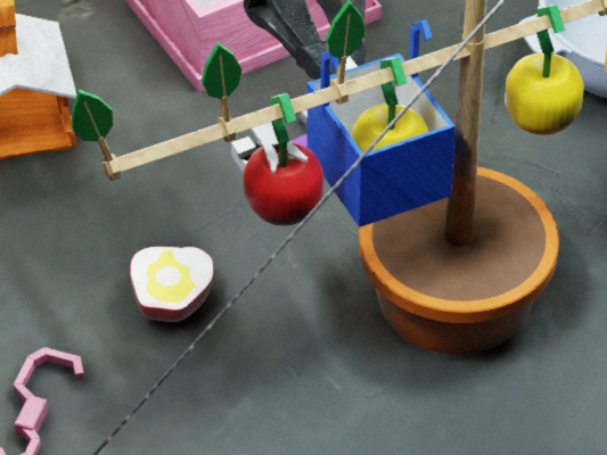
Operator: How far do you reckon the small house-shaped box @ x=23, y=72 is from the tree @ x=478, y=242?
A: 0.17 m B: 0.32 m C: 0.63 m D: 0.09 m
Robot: B
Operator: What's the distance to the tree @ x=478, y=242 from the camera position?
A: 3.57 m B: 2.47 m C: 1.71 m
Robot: C
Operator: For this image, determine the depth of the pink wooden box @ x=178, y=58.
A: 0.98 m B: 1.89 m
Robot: B
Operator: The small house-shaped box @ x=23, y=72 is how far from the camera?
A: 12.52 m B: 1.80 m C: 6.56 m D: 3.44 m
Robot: B
